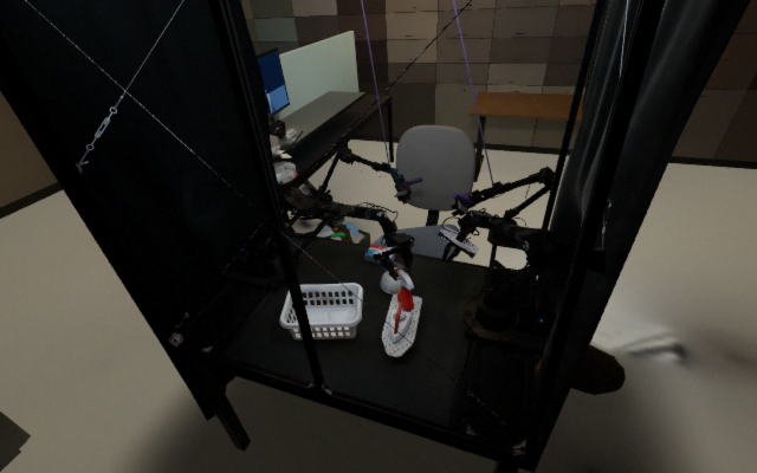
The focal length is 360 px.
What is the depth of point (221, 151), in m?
1.410
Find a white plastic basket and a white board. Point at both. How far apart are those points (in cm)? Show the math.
White plastic basket: pixel (337, 324), depth: about 119.3 cm
White board: pixel (394, 350), depth: about 118.6 cm
Gap across the image: about 20.5 cm
Depth gap = 119.3 - 118.6 = 0.7 cm
Distance = sqrt(gap across the image^2 + depth gap^2) = sqrt(20.5^2 + 0.7^2) = 20.5 cm
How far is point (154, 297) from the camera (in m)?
1.215
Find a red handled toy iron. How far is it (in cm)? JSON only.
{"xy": [396, 318], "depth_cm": 120.7}
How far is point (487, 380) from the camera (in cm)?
112.1
